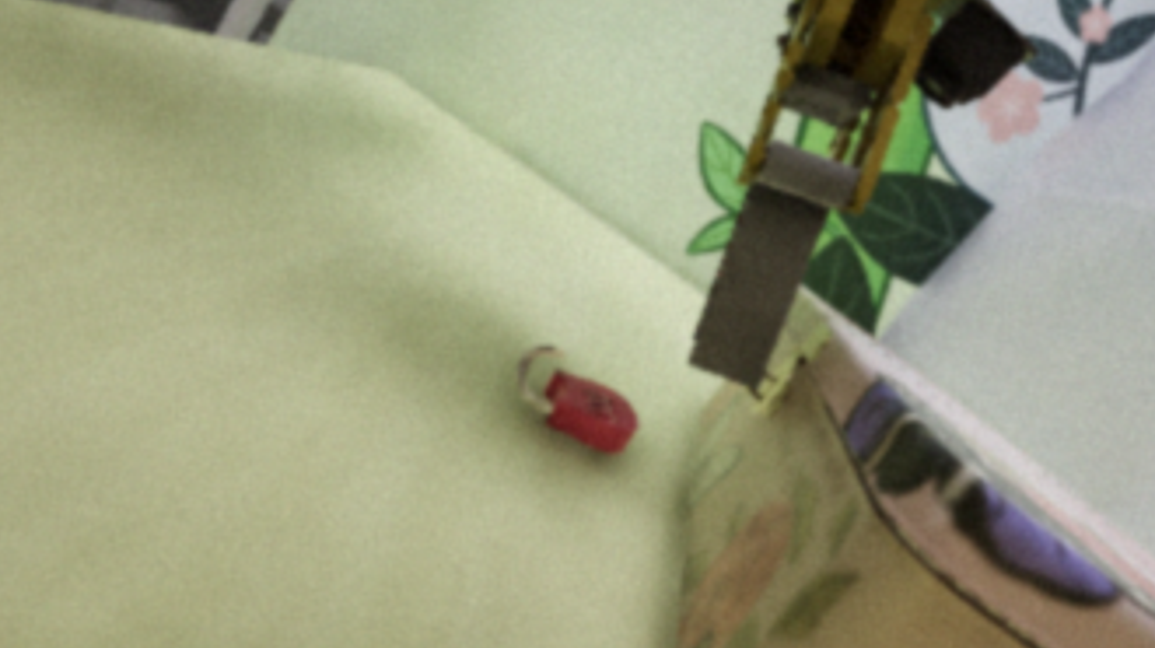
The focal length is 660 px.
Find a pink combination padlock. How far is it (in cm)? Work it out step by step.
Pixel: (568, 411)
Opposite edges: (521, 361), (625, 444)
Span in pixels = sqrt((625 - 521)**2 + (444 - 361)**2) = 133 px
Real span ~ 4.5 cm
Distance = focal length * real span / span in pixels = 660 * 4.5 / 133 = 22.3 cm
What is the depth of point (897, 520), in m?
0.112
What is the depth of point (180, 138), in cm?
22.6
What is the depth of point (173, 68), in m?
0.277
